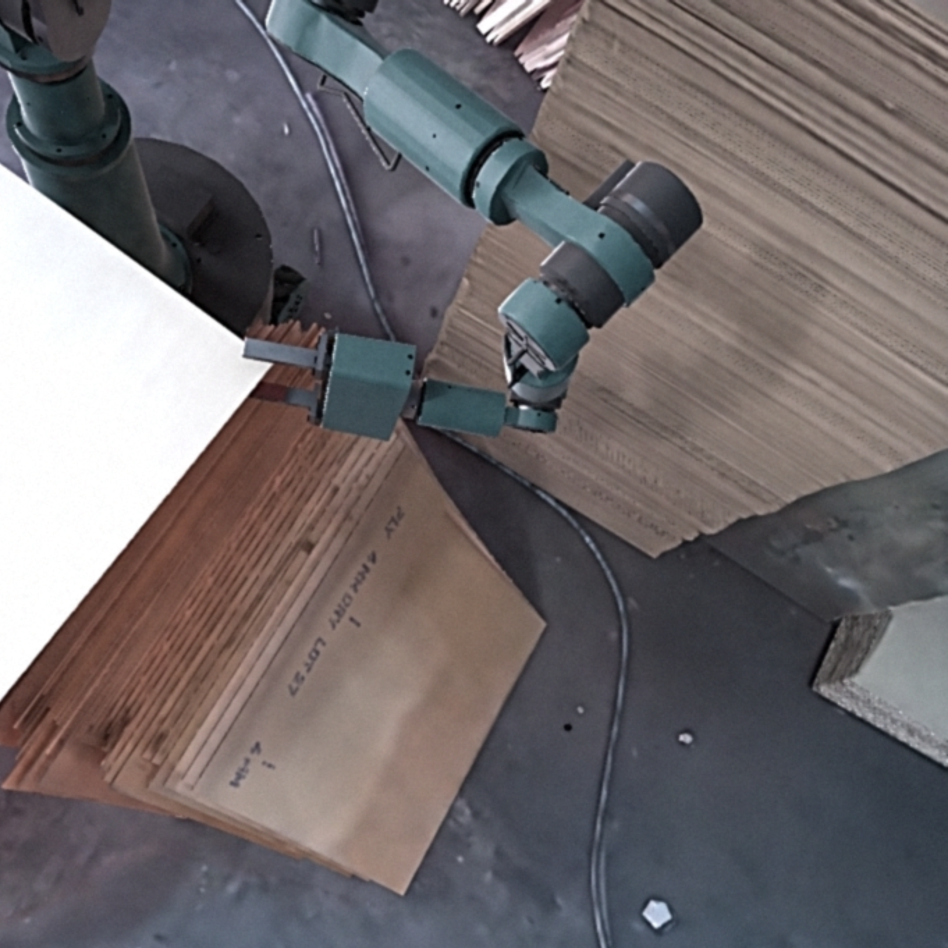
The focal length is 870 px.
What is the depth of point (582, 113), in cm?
89.1
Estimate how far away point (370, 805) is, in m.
1.52
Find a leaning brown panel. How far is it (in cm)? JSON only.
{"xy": [362, 732], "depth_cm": 146.2}
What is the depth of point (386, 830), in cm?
156.8
